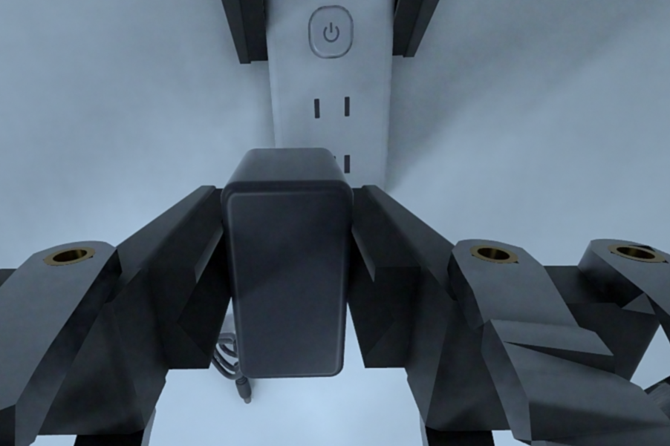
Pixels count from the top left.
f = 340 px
- Does the black power adapter at [286, 264] fit in 1.2 centimetres of space side to side?
(A) Yes
(B) No
- B
- Compute the depth of the black power adapter at [286, 264] in camera coordinates.
(A) 8.0 centimetres
(B) 3.9 centimetres
(C) 1.9 centimetres
- A
- Estimate the camera's range to the black power adapter cable at [246, 393].
(A) 24.1 centimetres
(B) 91.3 centimetres
(C) 46.9 centimetres
- A
- how long is the black power adapter at [286, 264]
(A) 33.5 centimetres
(B) 19.4 centimetres
(C) 11.2 centimetres
(D) 6.5 centimetres
- D
